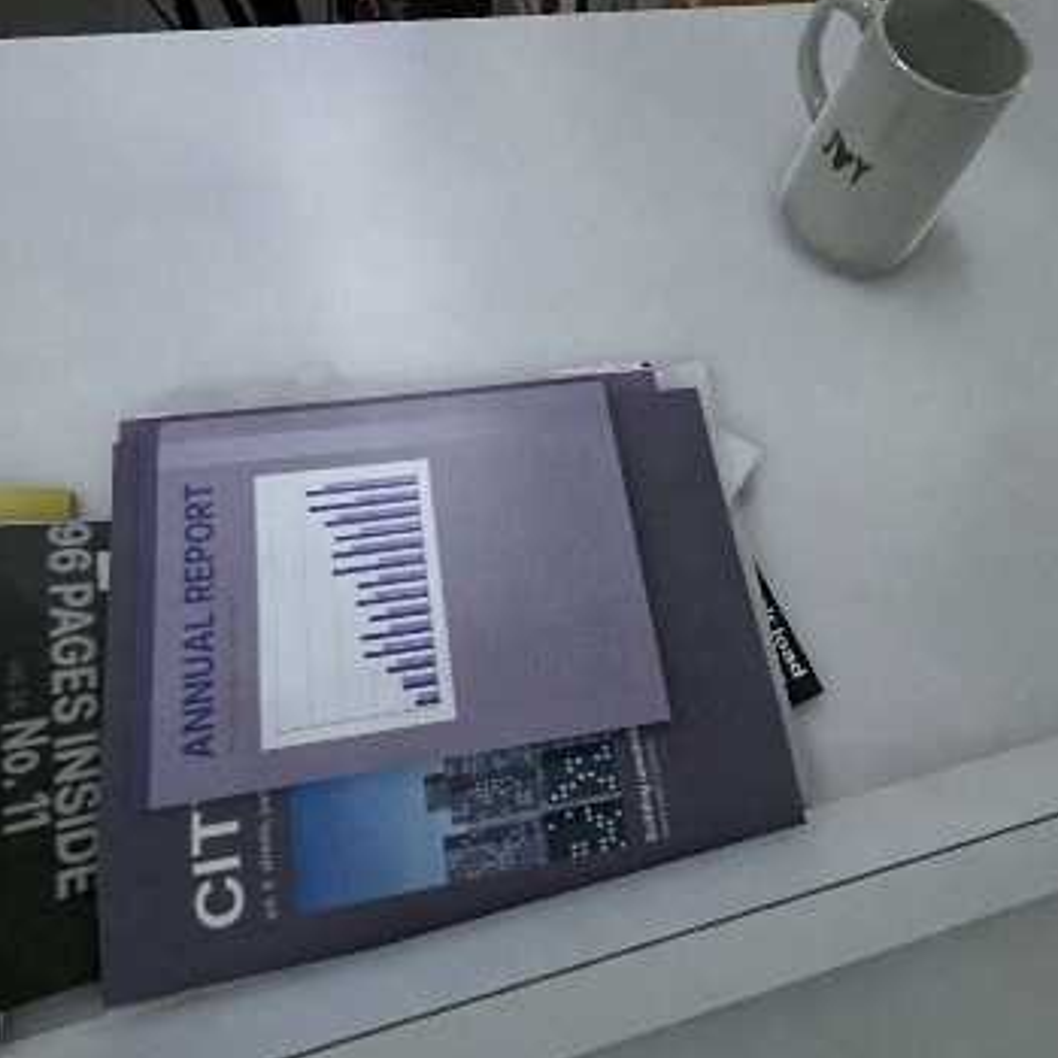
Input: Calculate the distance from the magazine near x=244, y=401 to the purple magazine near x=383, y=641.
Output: 150 mm
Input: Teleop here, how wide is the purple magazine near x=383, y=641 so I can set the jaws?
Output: 294 mm
